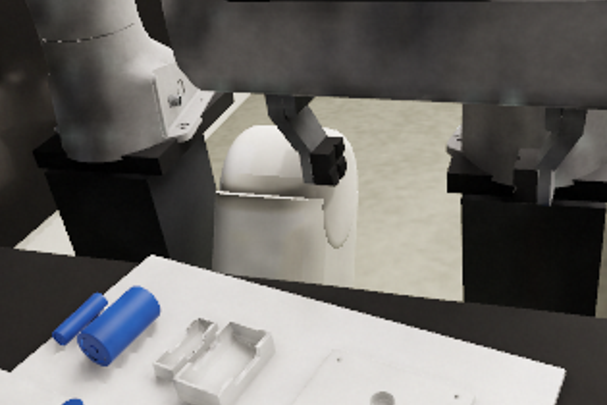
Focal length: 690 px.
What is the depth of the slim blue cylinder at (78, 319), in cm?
54.1
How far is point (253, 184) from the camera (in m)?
0.782
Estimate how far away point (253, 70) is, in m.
0.276
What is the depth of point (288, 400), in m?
0.483
